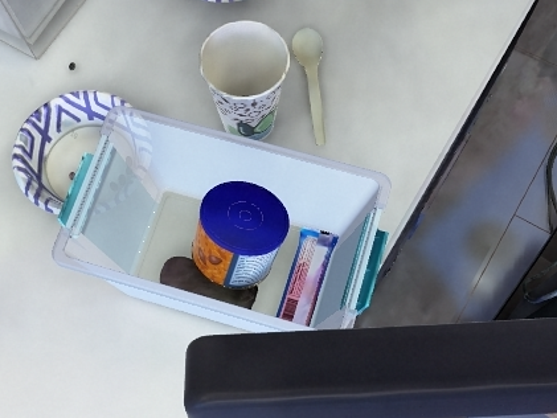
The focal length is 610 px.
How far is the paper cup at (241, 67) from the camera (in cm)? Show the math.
Physical size ≈ 11.6 cm
Edges: (225, 129), (254, 21)
Apparent size = sqrt((254 - 225)^2 + (129 - 21)^2) = 112 px
Depth = focal length * physical size / apparent size = 610 * 11.6 / 112 = 63.2 cm
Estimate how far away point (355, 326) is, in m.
1.51
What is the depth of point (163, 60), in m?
0.73
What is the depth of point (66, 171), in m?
0.69
